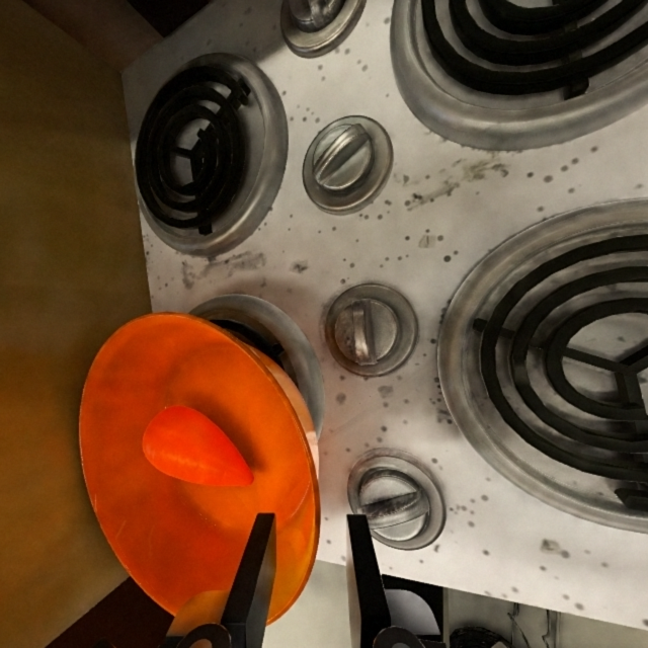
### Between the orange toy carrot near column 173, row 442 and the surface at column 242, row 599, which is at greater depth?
The orange toy carrot near column 173, row 442

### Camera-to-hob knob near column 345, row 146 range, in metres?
Around 0.142 m

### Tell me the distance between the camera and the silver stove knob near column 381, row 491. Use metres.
Around 0.150 m

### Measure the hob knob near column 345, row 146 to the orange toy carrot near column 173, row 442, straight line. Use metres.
Around 0.182 m

